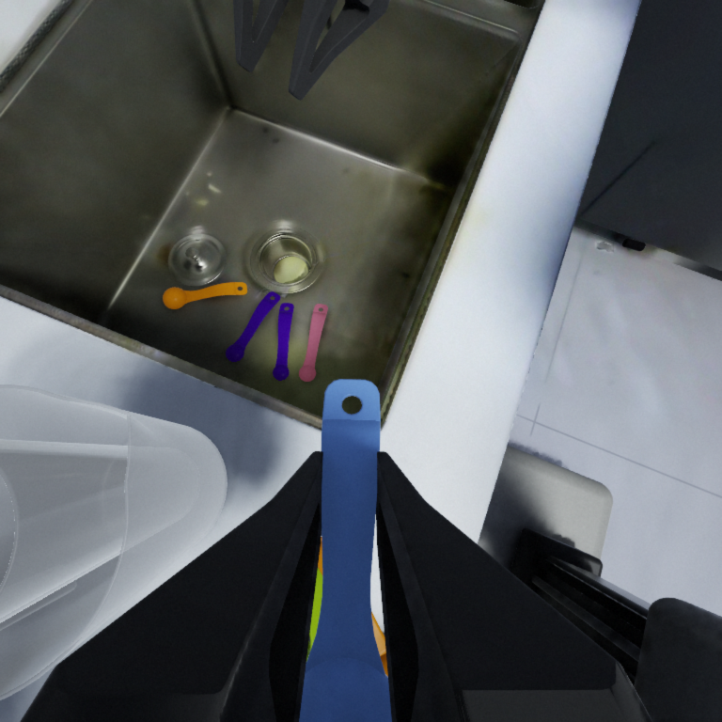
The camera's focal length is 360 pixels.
In the photo, the purple measuring spoon at (235, 352) is found to the left of the gripper.
Projected onto the approach axis, the distance from the fingertips to the pink measuring spoon at (308, 364) comes to 33.3 cm.
Along the tool axis, the orange measuring spoon at (175, 294) sits beyond the tool tip by 37.5 cm.
Depth-wise, along the approach, the purple measuring spoon at (235, 352) lies in front of the fingers by 33.6 cm.
